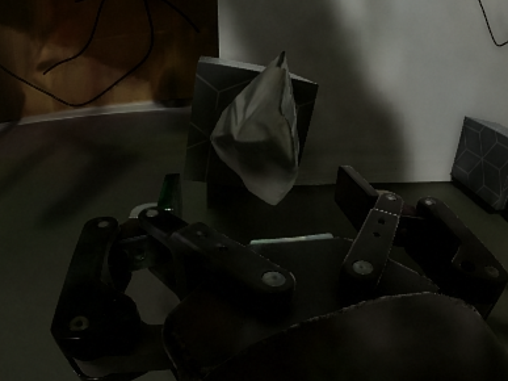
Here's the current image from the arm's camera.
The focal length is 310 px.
Quick one: lateral offset from the jaws to point (168, 297)? Answer: 65 millimeters to the left
How far is point (414, 40) from the fingertips, broken down into sideways, up-down and forward-back? Answer: 281 millimeters to the right / 110 millimeters up / 247 millimeters forward
How far should the hand move laterally to line up with point (360, 164)? Answer: 213 millimeters to the right
Which way, up or down in its own camera frame, should the end effector shift to point directly at point (168, 297)? Answer: down
How far apart are the jaw tips and the tissue seen at (250, 129)? Answer: 64 millimeters
Is the gripper going to be short of point (360, 164) even after moving 500 millimeters in the direction it points? Answer: no
Distance the end effector must still advance to come level with point (168, 297)? Answer: 43 millimeters
